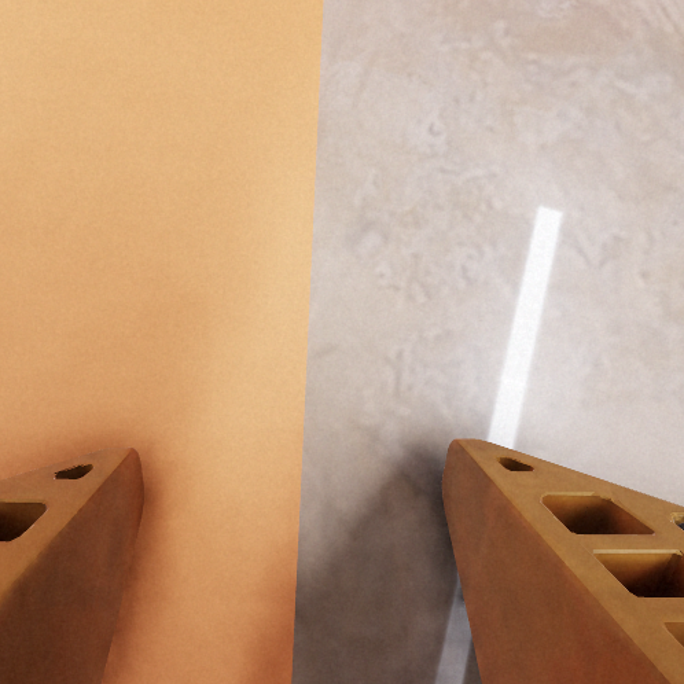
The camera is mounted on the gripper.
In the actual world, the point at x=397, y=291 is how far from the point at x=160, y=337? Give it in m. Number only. 0.050
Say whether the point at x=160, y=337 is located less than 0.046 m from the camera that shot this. no
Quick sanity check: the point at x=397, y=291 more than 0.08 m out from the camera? yes
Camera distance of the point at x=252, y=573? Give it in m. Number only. 0.099
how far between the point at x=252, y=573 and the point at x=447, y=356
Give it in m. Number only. 0.057
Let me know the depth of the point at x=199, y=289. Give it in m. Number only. 0.102
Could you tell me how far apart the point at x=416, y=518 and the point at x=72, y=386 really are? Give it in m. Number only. 0.073
